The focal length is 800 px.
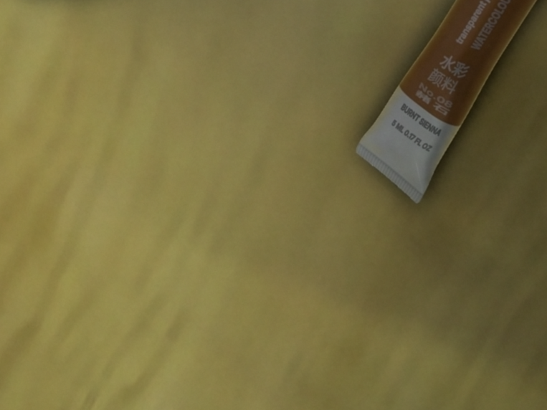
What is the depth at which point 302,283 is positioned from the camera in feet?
0.658

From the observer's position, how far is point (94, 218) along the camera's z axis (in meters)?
0.220

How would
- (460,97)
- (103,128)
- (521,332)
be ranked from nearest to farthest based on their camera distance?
(460,97), (521,332), (103,128)

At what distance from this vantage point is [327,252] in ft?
0.637

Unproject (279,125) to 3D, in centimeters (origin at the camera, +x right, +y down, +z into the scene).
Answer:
(0.1, -1.8, 18.7)

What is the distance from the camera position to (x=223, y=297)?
212mm

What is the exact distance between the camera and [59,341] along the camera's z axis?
0.800 feet

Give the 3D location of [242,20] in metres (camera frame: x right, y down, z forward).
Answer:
(-0.007, -0.041, 0.180)

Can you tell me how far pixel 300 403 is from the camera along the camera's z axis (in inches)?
8.48

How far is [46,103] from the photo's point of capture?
0.693 ft

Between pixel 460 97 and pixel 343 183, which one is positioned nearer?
pixel 460 97

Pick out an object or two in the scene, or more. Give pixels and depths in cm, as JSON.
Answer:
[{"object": "reddish brown paint tube", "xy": [414, 146], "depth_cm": 16.5}]

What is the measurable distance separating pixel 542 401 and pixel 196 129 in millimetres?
104

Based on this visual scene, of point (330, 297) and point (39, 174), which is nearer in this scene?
point (330, 297)

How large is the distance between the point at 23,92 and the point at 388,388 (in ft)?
0.402

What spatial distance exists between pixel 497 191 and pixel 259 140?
0.056 metres

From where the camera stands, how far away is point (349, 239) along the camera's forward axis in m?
0.190

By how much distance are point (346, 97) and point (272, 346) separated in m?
0.072
